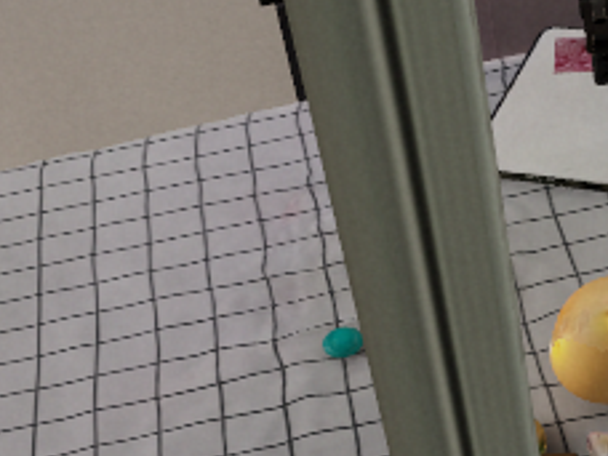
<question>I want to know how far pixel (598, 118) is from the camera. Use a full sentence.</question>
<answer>The depth at pixel (598, 118) is 4.6 ft.</answer>
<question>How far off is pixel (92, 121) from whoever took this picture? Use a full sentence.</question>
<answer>From the viewpoint of this photo, pixel (92, 121) is 9.1 ft away.</answer>
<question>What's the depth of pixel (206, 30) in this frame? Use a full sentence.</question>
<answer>Pixel (206, 30) has a depth from the camera of 9.6 ft.</answer>
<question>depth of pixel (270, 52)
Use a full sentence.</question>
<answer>Pixel (270, 52) sits 9.3 ft from the camera.</answer>
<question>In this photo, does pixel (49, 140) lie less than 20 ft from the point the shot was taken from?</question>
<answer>yes</answer>
